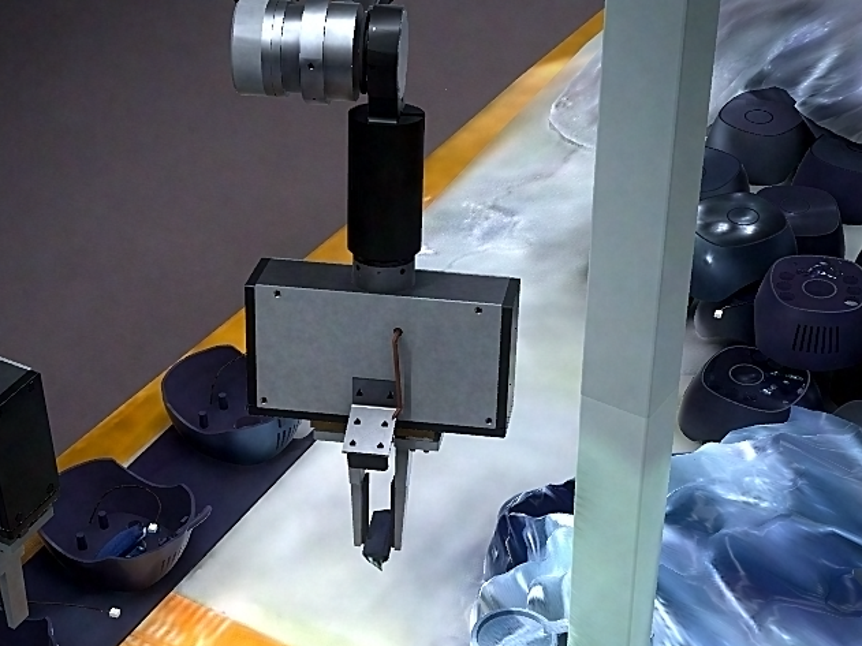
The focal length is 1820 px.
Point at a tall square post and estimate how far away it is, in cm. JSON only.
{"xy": [652, 36], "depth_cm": 70.9}
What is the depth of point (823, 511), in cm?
103.1
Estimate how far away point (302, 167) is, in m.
2.992
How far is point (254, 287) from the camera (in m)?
1.031
